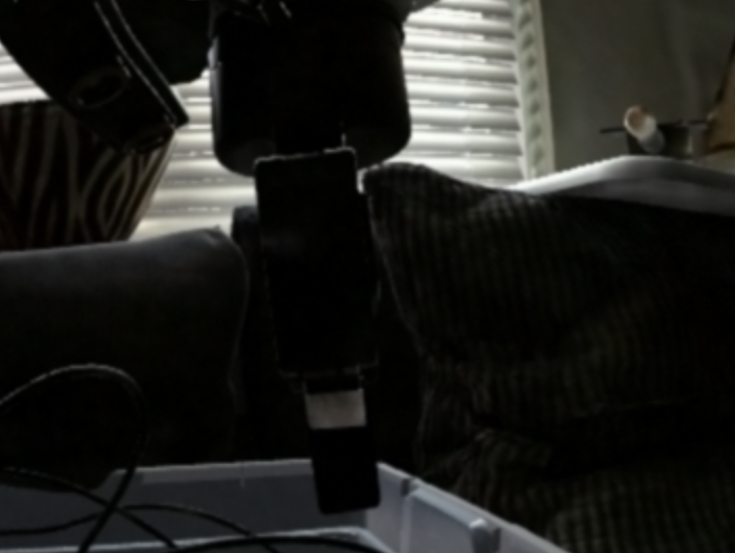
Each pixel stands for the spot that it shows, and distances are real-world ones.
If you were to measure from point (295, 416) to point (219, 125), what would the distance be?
443 millimetres

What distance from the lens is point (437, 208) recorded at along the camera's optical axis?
532 mm

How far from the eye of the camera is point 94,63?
20.3 cm

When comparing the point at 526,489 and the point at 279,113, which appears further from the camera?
the point at 526,489

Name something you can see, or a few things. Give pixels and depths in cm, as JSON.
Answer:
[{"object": "dark grey pillow", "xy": [682, 393], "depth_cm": 44.0}]

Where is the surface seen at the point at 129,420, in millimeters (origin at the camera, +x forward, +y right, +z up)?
(524, -201, -117)

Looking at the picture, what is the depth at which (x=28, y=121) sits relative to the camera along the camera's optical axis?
2.093 feet

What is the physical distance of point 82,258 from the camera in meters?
0.598

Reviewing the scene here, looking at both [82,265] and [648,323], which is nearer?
[648,323]

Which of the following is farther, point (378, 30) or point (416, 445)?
point (416, 445)

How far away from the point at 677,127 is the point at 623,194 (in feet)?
0.297

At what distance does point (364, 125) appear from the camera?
217 mm

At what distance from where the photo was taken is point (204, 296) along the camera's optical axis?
0.622m

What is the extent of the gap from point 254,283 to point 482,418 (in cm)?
31.0

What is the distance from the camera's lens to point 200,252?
25.70 inches

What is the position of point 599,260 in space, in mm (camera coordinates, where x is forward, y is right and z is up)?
(496, 180, 14)

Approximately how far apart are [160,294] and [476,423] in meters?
0.308

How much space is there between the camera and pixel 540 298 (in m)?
0.489
